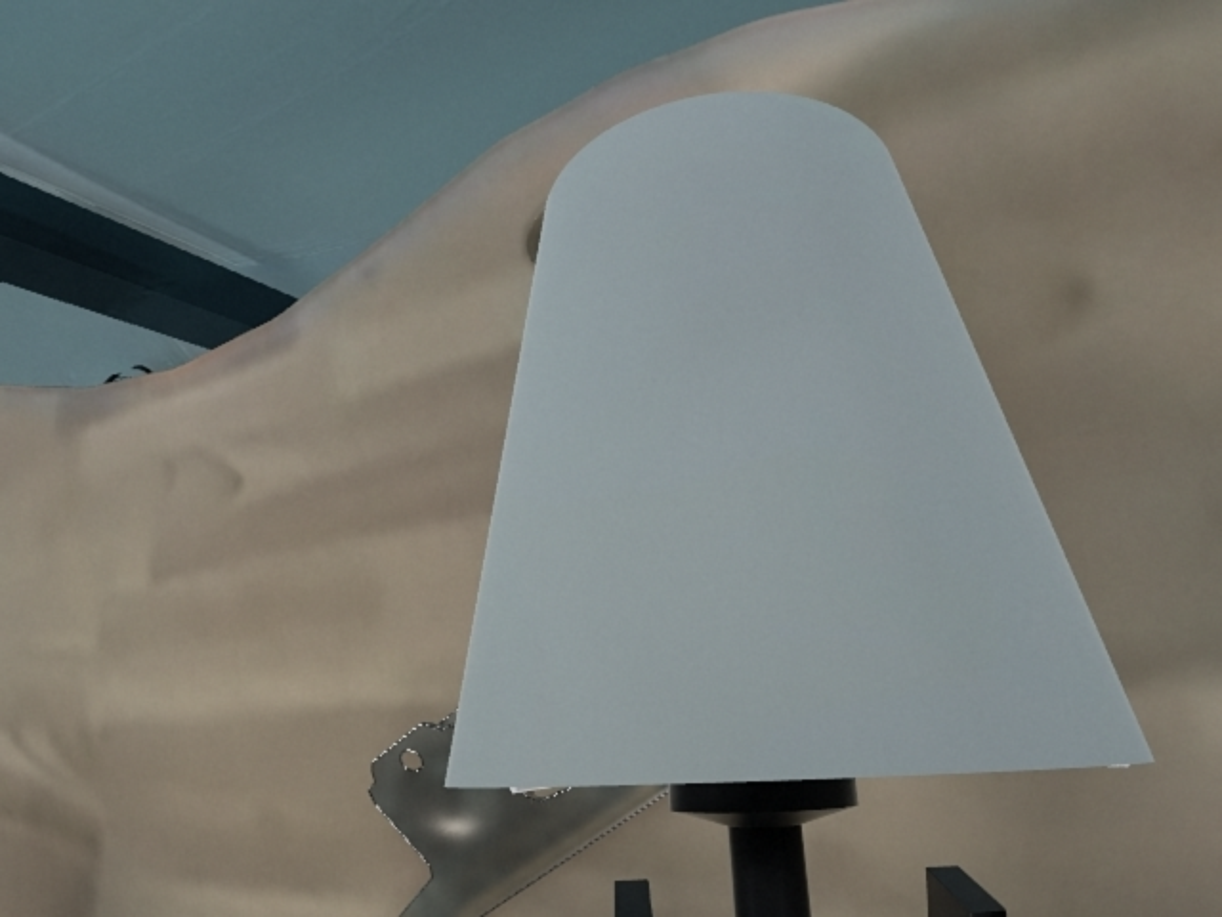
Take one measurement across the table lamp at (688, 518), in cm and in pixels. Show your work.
Actual size ≈ 17.3 cm
Edges: (548, 195), (819, 817)
Size in pixels = √((819 − 548)² + (817 − 195)²) = 678 px
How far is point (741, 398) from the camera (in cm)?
16.5
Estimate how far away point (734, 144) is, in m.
0.204
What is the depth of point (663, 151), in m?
0.208
